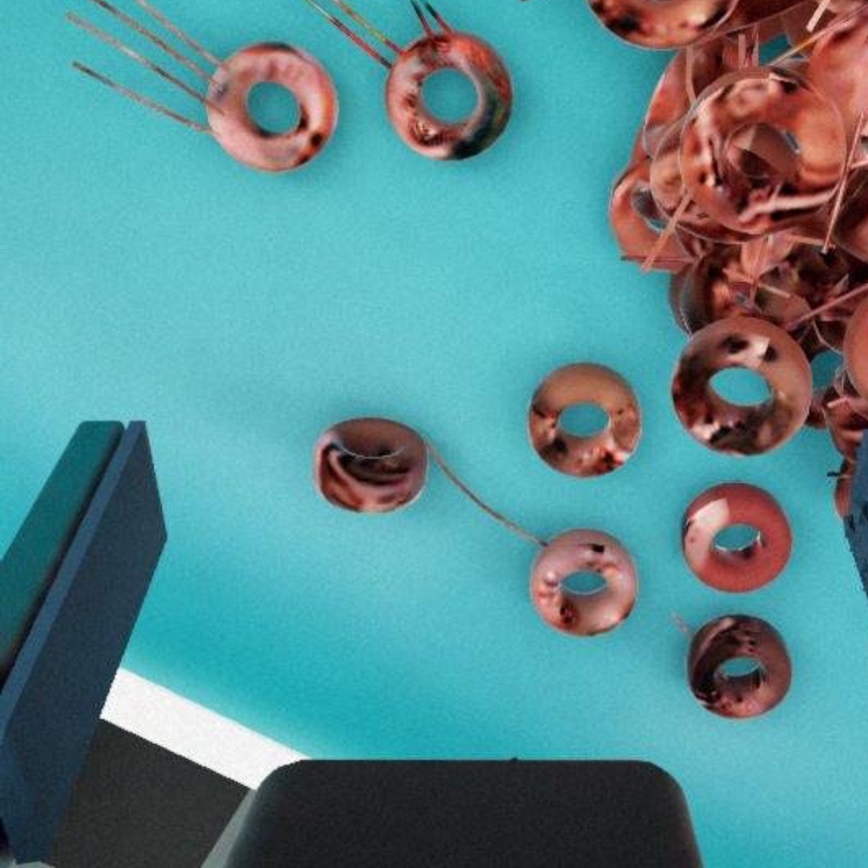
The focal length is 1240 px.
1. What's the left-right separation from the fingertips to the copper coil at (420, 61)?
left by 18 mm
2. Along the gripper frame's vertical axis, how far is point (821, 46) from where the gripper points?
up by 40 mm
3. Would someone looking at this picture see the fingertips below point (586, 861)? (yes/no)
no
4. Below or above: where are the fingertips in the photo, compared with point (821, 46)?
below
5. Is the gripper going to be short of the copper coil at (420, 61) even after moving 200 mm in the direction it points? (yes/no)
no
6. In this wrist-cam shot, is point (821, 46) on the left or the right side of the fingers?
right
